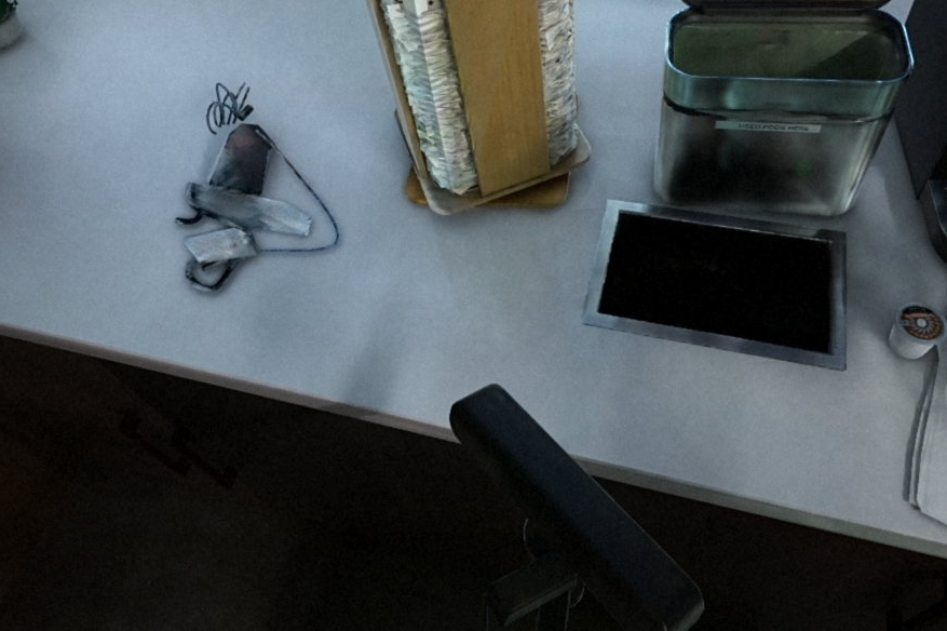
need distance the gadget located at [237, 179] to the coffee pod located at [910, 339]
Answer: 833 mm
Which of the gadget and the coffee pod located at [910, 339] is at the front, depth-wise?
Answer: The coffee pod
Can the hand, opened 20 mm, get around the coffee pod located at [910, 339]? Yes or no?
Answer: No
